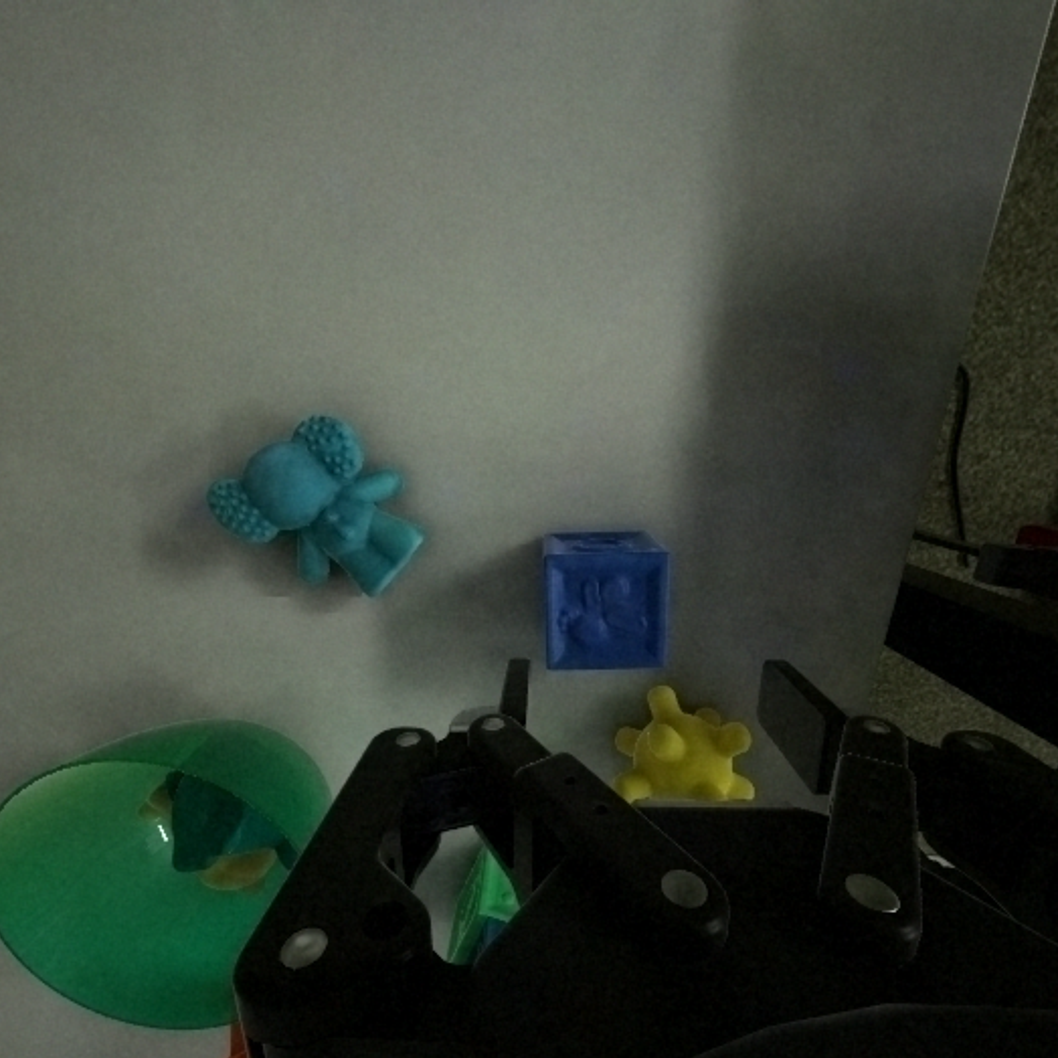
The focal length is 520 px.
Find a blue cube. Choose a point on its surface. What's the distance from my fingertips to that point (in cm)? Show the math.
Where the fingertips would meet: at (641, 675), depth ~ 17.1 cm
Blue cube: at (624, 569), depth ~ 22.2 cm
Forward = object depth - fingertip depth = 22.2 - 17.1 = 5.1 cm
Right of the fingertips ~ 0.3 cm
Down from the fingertips ~ -3.6 cm
Straight-line distance = sqrt(forward**2 + right**2 + down**2) = sqrt(5.1**2 + 0.3**2 + (-3.6)**2) = 6.2 cm
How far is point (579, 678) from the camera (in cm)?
29.3
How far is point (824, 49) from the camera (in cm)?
21.6
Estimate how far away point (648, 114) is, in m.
0.222
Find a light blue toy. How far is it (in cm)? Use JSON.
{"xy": [326, 466], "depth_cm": 23.3}
